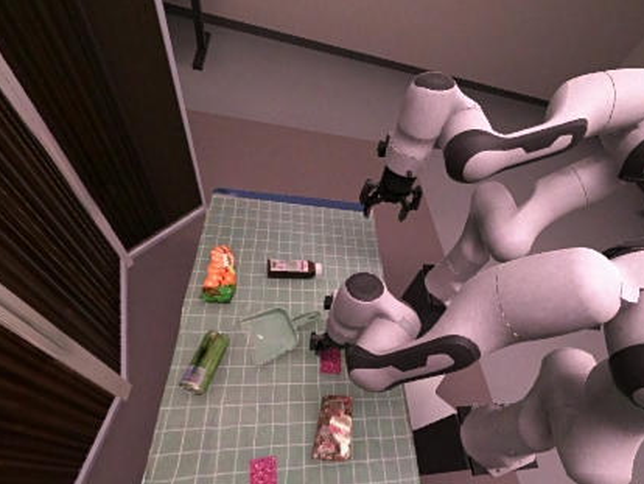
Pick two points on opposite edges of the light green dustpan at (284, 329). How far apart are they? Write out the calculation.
Actual size ~ 20.5 cm
Edge pixels: (247, 343), (320, 316)
Apparent size = sqrt((320 - 247)**2 + (343 - 316)**2) = 78 px
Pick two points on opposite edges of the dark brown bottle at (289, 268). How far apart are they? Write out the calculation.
Actual size ~ 14.1 cm
Edge pixels: (267, 268), (315, 270)
Apparent size = sqrt((315 - 267)**2 + (270 - 268)**2) = 48 px
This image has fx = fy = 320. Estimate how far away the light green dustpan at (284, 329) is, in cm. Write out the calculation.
Distance = focal length * actual size / apparent size = 320 * 20.5 / 78 = 84.1 cm
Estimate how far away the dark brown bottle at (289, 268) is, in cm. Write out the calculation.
Distance = focal length * actual size / apparent size = 320 * 14.1 / 48 = 94.0 cm
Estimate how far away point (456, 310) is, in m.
0.44
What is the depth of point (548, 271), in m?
0.36
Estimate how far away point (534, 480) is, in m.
1.57
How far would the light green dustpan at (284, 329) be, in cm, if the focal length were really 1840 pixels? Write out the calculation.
Distance = focal length * actual size / apparent size = 1840 * 20.5 / 78 = 483.6 cm
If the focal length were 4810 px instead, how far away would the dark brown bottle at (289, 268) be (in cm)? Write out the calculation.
Distance = focal length * actual size / apparent size = 4810 * 14.1 / 48 = 1412.9 cm
